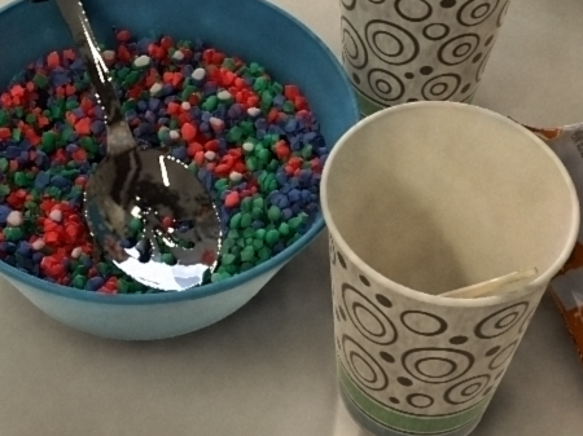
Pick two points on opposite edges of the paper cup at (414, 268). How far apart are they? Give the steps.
Real size ≈ 12.7 cm
Opposite edges: (342, 402), (498, 114)
Size in pixels = √((498 - 342)² + (402 - 114)²) = 328 px
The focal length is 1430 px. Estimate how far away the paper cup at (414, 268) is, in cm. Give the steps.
Distance from the camera = focal length · real size / size in pixels = 1430 · 12.7 / 328 = 55.4 cm
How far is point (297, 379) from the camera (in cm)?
56.1
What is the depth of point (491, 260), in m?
0.55
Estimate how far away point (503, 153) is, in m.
0.52
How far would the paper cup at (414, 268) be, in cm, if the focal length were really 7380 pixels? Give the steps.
Distance from the camera = focal length · real size / size in pixels = 7380 · 12.7 / 328 = 285.8 cm
